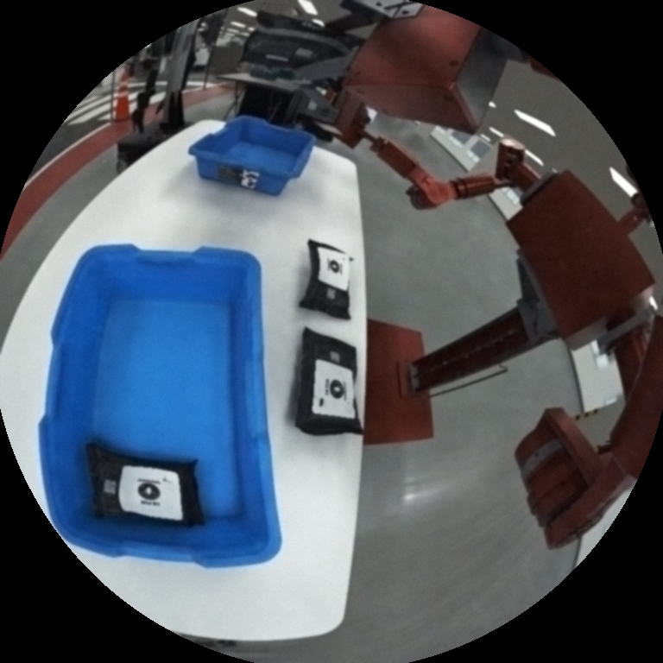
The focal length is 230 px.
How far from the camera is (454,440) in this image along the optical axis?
1.340 meters

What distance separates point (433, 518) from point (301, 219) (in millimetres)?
1654

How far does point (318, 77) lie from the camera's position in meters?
0.125

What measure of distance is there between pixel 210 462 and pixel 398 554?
1375 mm

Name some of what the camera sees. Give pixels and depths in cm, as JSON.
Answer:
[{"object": "empty blue bin", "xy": [219, 159], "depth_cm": 31.3}, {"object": "black packet", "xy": [107, 468], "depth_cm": 12.7}]

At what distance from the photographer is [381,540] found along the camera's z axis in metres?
0.866

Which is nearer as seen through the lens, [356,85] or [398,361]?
[356,85]

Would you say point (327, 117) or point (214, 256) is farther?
point (327, 117)

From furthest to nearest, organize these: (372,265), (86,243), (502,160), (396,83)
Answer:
(372,265)
(502,160)
(86,243)
(396,83)

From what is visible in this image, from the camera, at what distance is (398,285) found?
1735 millimetres

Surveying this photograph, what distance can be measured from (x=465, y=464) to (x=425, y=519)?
1.722ft

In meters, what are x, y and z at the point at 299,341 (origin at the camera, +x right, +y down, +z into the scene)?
(-0.044, 0.014, 0.319)

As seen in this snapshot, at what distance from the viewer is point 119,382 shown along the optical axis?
0.190 m

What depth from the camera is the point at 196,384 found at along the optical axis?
0.236 metres

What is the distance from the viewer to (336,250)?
1.197 ft

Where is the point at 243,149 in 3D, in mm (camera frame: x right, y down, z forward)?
(-240, -492, 469)

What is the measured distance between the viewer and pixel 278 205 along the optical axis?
1.380 feet

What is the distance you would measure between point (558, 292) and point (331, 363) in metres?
0.434
